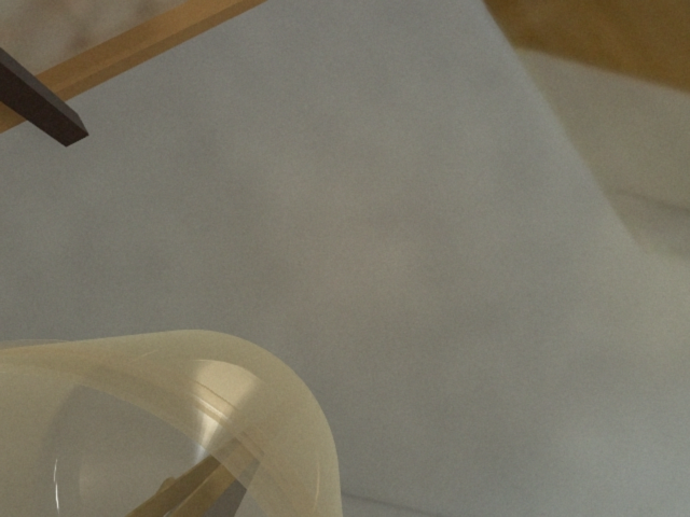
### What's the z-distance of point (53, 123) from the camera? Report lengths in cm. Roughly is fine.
It's roughly 73 centimetres from the lens.

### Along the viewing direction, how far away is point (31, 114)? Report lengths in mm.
It's about 693 millimetres away.

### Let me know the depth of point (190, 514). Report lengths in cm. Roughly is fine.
That's 12 centimetres.

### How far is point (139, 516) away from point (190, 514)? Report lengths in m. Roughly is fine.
It's about 0.01 metres.

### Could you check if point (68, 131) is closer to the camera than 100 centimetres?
Yes.

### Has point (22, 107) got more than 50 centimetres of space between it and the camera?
Yes.

